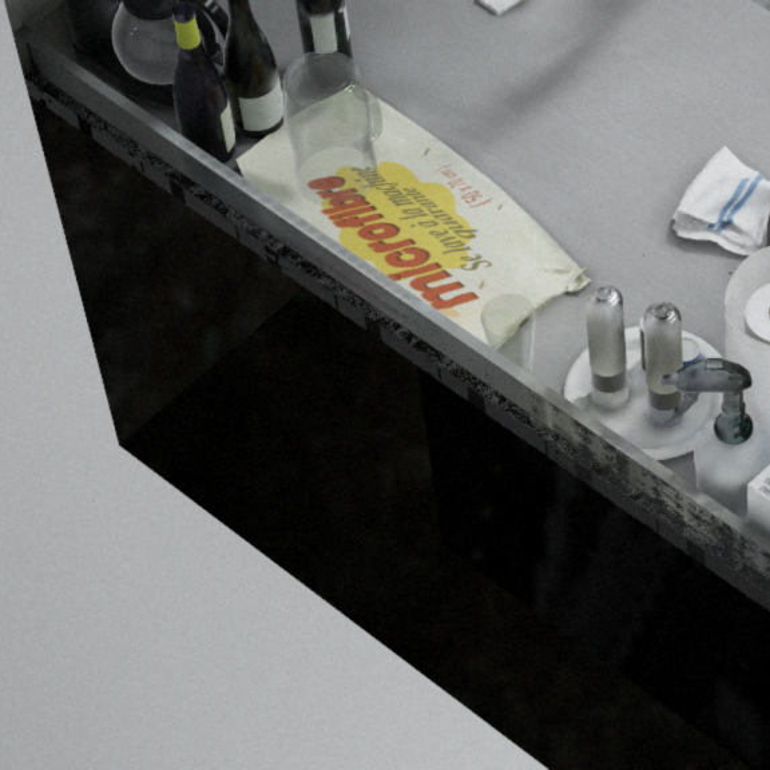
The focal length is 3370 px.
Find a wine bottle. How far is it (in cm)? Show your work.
Location: (207, 87)
Edges: (172, 88), (221, 78)
Size in the image = √((221 − 172)² + (88 − 78)²) = 50 px
True size ≈ 7.1 cm
Depth = focal length × true size / size in the image = 3370 × 7.1 / 50 = 478.5 cm
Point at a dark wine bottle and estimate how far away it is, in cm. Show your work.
Location: (242, 75)
Edges: (224, 73), (276, 63)
Size in the image = √((276 − 224)² + (73 − 63)²) = 53 px
True size ≈ 7.6 cm
Depth = focal length × true size / size in the image = 3370 × 7.6 / 53 = 483.2 cm
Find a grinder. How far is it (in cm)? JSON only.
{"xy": [602, 313], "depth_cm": 442.3}
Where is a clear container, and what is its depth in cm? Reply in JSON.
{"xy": [328, 142], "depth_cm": 472.7}
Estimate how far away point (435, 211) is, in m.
4.82
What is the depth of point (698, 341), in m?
4.63
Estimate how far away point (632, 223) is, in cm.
479.2
